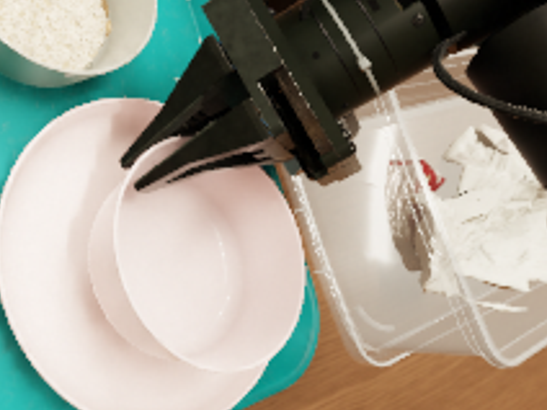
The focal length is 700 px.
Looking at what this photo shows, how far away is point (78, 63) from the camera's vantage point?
0.391 meters

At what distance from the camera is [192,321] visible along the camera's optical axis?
382mm

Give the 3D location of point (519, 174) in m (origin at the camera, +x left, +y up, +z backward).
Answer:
(-0.180, 0.024, -0.576)

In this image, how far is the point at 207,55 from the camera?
1.029 ft

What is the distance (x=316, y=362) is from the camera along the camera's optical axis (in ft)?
1.568

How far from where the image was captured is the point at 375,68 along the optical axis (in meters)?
0.313

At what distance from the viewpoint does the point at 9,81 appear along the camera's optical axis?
14.62 inches

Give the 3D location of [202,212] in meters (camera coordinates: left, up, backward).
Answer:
(0.042, -0.004, -0.406)

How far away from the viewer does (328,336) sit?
0.492 meters

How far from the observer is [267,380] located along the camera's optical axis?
428 millimetres

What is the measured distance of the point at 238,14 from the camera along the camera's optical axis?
0.311m
